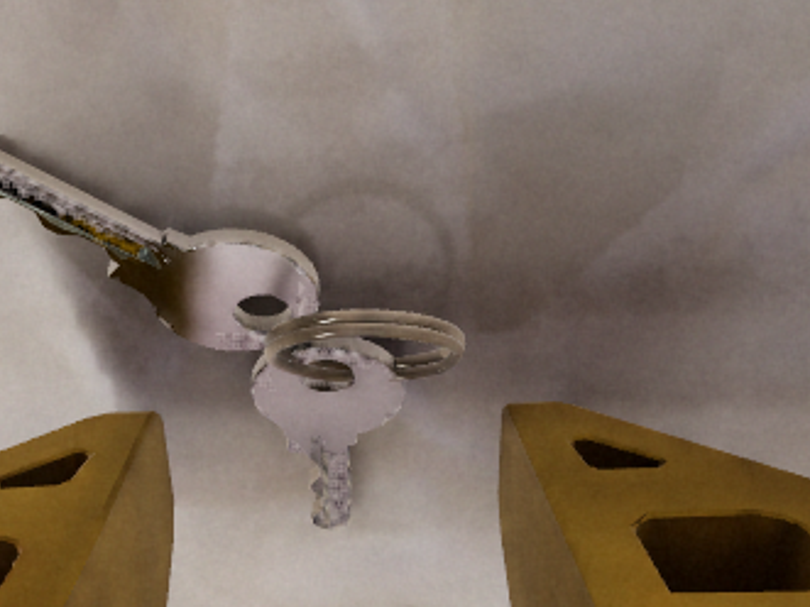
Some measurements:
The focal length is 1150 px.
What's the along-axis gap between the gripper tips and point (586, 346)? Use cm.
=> 0.6
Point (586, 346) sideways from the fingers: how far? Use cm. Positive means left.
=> -2.3
